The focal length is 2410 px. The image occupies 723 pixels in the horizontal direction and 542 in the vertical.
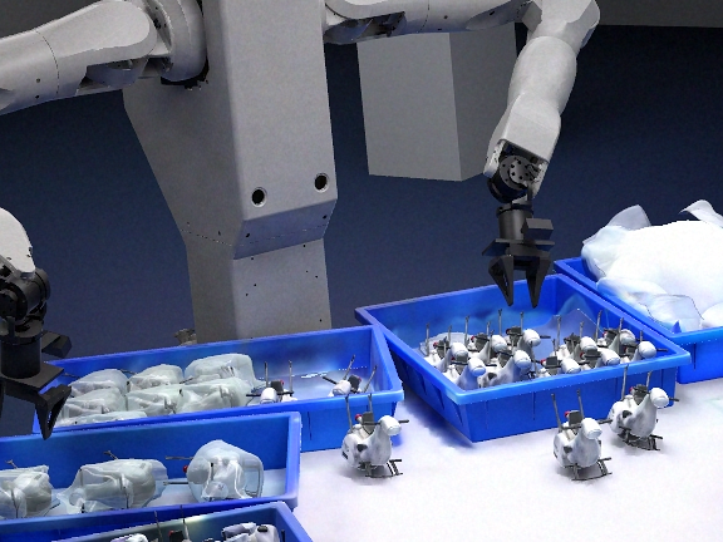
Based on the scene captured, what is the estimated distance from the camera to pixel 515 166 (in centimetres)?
391.1

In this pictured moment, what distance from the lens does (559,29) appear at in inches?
162.98

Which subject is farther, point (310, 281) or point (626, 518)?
point (310, 281)

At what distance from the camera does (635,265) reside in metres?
4.04

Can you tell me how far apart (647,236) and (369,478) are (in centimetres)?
82.8

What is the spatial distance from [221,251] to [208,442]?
48.2 cm

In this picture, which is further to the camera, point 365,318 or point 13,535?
point 365,318

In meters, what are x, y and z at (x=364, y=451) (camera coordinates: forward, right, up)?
(3.510, 0.005, -0.263)

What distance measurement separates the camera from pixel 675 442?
139.91 inches

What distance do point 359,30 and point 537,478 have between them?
0.96 metres

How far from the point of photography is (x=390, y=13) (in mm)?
4045

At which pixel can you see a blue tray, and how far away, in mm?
(288, 520), 3137 mm

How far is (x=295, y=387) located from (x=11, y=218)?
0.74 metres

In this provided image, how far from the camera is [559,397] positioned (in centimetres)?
364.9

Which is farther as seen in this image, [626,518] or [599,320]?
[599,320]

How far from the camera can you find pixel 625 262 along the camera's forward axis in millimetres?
4057

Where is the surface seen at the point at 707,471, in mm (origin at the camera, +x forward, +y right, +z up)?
(3423, 492, -285)

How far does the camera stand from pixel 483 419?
362.4cm
